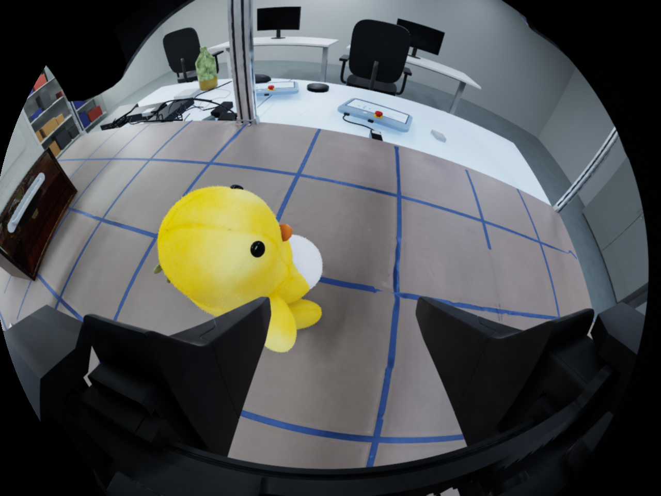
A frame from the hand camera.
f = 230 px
**Question:** Quick one: depth of the yellow plush toy at (203, 238)? Roughly is fine.
**Answer:** Roughly 15 centimeters.

**Question:** How far does the camera sit from the point at (504, 352)? Roughly is fine.
**Answer:** Approximately 5 centimeters.

**Question:** For the bottle at (206, 84) and the dark brown drawer box at (72, 190), whose distance to the camera is larger?
**Answer:** It would be the bottle.

**Question:** I need the actual distance from the yellow plush toy at (203, 238) to the dark brown drawer box at (72, 190), not the on-screen one. Roughly is fine.
**Answer:** Roughly 85 centimeters in a straight line.

**Question:** How far does the point at (346, 260) lie from the point of view of this shot? Roughly is fine.
**Answer:** 41 centimeters from the camera.

**Question:** Guess how far the point at (362, 256) is from the lens. Roughly is fine.
**Answer:** I'd say 41 centimeters.

